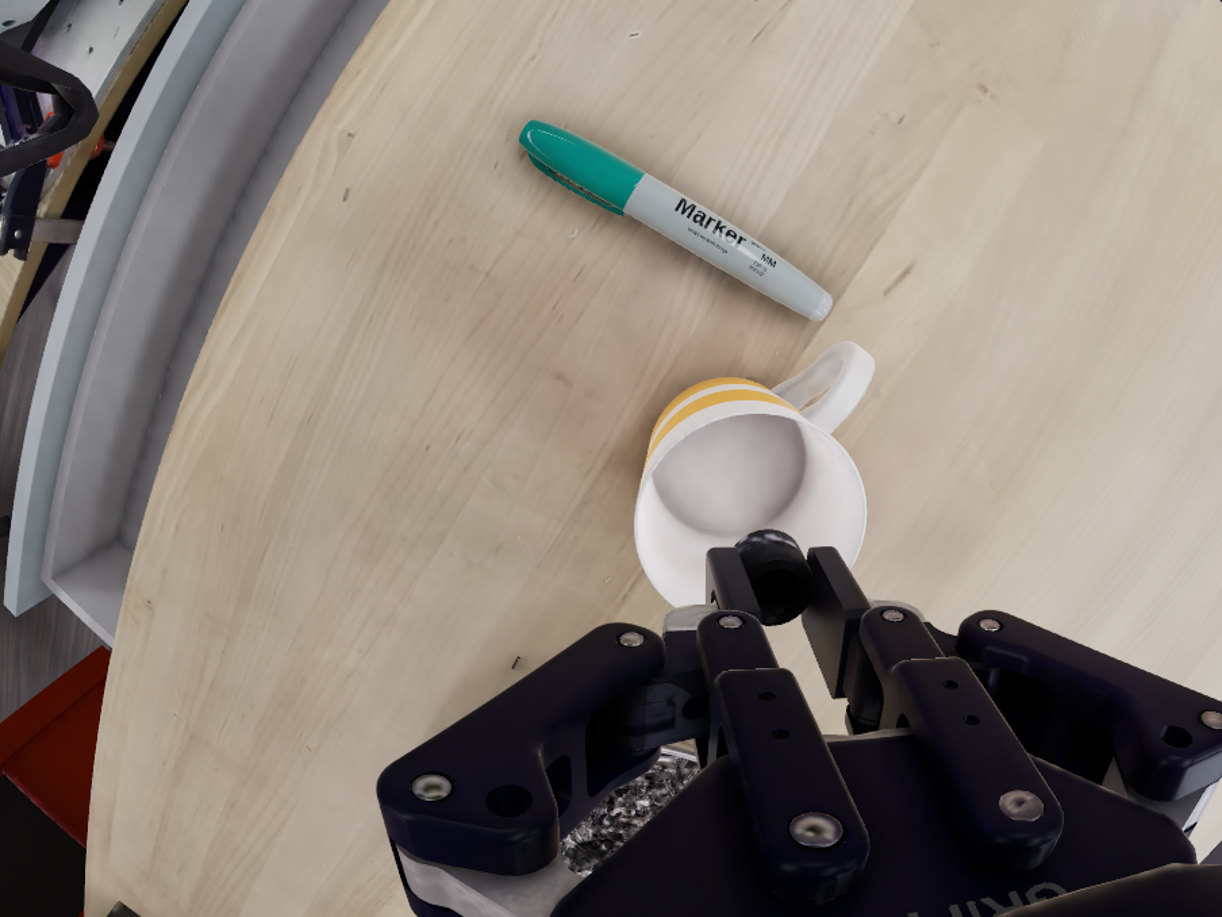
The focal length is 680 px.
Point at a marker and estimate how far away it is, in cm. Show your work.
Pixel: (679, 219)
Opposite edges: (632, 190), (829, 308)
Size in pixels = sqrt((829 - 632)^2 + (308 - 190)^2) = 230 px
Physical size ≈ 8.7 cm
Depth = focal length * physical size / size in pixels = 680 * 8.7 / 230 = 25.7 cm
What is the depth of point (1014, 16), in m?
0.24
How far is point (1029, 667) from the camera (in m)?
0.10
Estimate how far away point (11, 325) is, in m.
0.38
